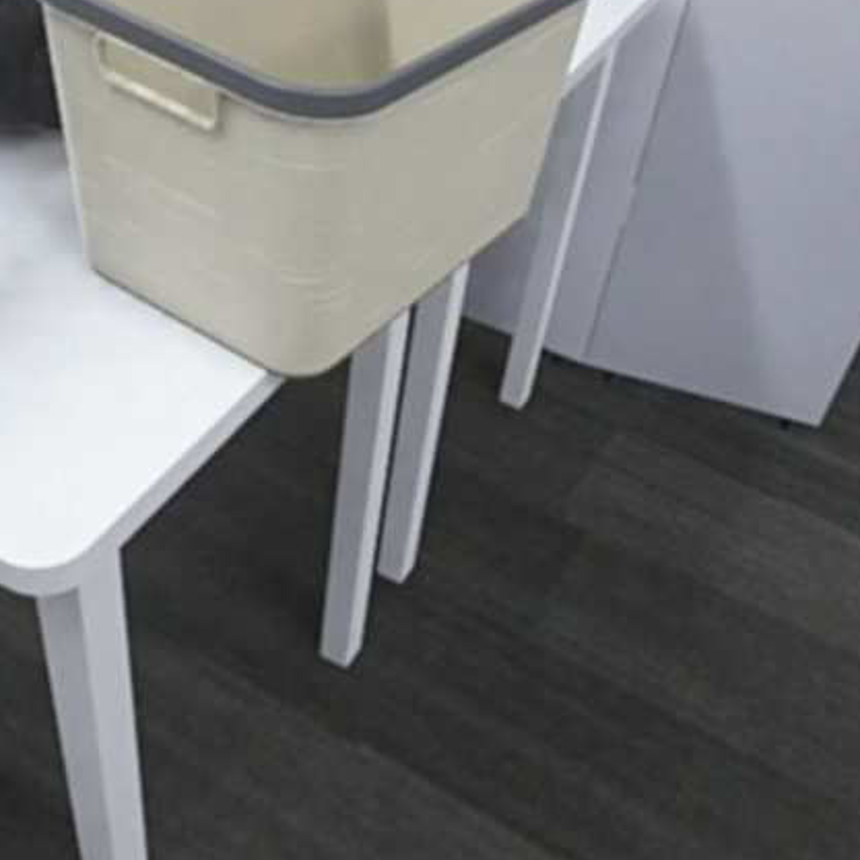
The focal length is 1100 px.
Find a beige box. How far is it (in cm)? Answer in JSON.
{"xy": [355, 174], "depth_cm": 62.9}
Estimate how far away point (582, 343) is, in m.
1.922
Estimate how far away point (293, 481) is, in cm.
167.1
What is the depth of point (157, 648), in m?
1.419
